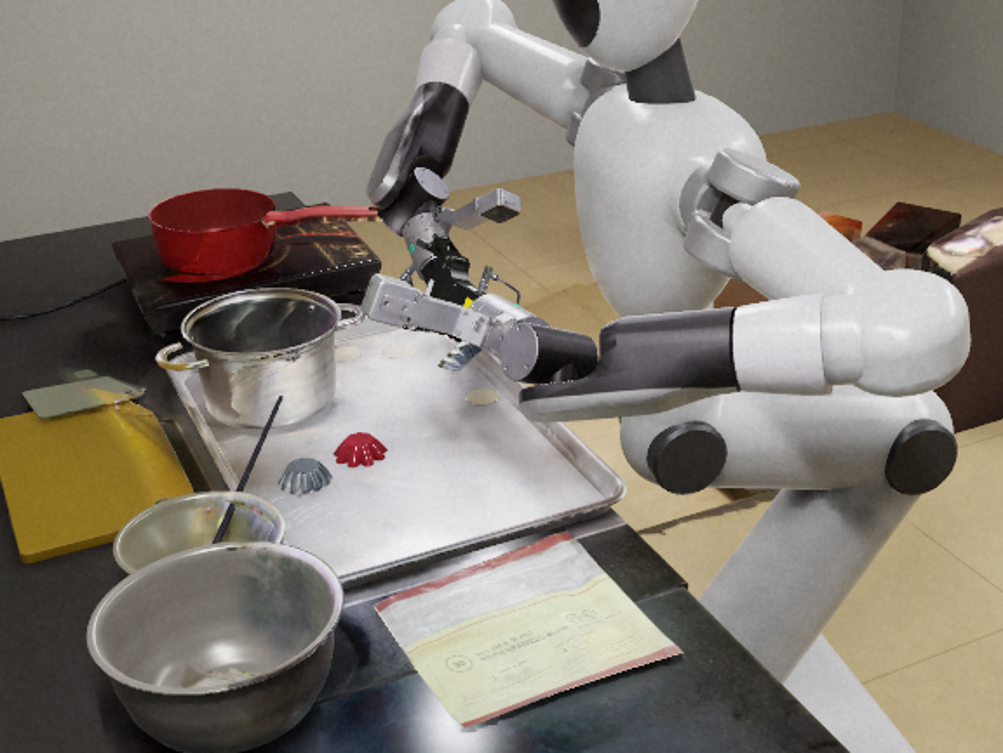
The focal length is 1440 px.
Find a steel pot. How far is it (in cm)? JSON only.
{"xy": [296, 328], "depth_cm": 194.6}
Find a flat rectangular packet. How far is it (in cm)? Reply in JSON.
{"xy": [497, 612], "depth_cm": 147.3}
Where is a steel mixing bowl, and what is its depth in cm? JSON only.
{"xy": [279, 607], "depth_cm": 141.3}
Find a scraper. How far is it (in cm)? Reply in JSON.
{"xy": [108, 387], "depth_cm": 192.1}
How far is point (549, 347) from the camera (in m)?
1.373
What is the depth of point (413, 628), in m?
1.459
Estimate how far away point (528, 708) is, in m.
1.354
